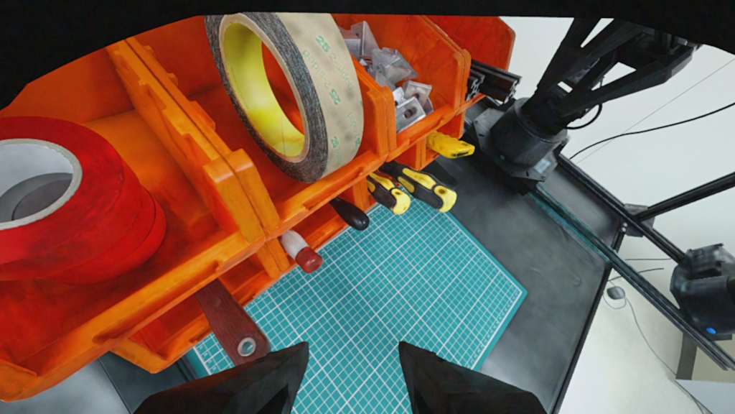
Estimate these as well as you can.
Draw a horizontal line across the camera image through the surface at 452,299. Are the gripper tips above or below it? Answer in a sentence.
In the camera image, the gripper tips are below the surface at 452,299.
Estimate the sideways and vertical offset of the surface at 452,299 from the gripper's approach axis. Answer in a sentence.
The alignment correction needed for the surface at 452,299 in gripper coordinates is 14.7 cm to the right and 8.8 cm down.
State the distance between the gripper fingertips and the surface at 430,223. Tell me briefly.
36.8 cm away.
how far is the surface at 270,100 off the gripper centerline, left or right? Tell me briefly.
Roughly 6.6 cm to the left for the surface at 270,100.
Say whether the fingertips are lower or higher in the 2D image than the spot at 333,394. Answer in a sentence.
The fingertips are higher in the 2D image.
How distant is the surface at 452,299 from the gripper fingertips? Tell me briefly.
Roughly 32.7 cm.
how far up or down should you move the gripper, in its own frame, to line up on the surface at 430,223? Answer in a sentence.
The gripper's vertical error to the surface at 430,223, expressed in its own frame, is 2.8 cm up.
